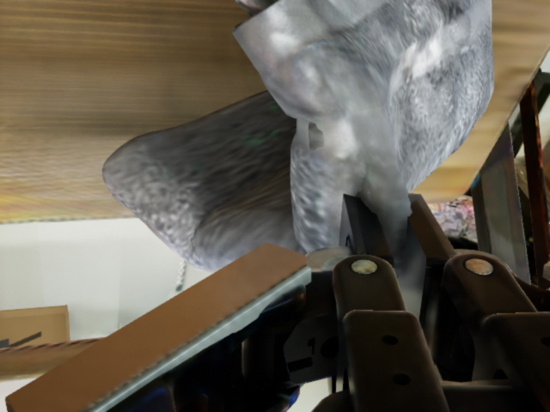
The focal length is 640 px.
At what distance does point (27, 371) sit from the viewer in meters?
0.261

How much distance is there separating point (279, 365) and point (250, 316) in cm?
1.8

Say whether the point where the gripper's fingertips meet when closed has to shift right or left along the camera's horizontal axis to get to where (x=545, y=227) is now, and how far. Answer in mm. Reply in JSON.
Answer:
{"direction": "right", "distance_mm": 137}

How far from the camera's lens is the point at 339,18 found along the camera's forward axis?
17.2 cm

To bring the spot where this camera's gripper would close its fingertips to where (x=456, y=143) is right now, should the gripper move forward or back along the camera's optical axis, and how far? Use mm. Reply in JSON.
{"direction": "forward", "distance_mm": 87}

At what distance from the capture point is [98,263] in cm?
151.7

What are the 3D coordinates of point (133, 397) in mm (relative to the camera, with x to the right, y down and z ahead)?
(-19, 26, 87)

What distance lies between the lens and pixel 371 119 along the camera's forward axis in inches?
6.22

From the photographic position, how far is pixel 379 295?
0.376 feet

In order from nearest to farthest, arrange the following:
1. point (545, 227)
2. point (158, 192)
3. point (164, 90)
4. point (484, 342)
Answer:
1. point (484, 342)
2. point (158, 192)
3. point (164, 90)
4. point (545, 227)

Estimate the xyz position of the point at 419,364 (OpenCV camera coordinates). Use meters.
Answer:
(0.021, 0.022, 0.090)

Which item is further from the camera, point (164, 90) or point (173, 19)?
point (164, 90)

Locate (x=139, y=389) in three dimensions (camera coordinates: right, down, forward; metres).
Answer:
(-0.019, 0.026, 0.089)

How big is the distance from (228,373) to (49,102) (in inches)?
9.33

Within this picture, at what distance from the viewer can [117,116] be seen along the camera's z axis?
13.13 inches

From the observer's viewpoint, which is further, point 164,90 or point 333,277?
point 164,90

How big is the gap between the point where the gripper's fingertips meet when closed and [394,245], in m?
0.020

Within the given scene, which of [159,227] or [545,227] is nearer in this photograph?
[159,227]

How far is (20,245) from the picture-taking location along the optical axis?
140.6 cm

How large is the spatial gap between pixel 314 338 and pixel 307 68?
6.9cm

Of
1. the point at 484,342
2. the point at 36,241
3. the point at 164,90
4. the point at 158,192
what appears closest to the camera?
the point at 484,342

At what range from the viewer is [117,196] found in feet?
0.752

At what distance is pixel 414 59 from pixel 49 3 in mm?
165

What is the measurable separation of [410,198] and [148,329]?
0.086 meters

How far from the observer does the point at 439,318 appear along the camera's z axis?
128 mm

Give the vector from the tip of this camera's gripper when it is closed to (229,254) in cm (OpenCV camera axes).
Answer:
(-4.1, 0.9, 3.0)

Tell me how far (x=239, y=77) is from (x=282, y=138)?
85 millimetres
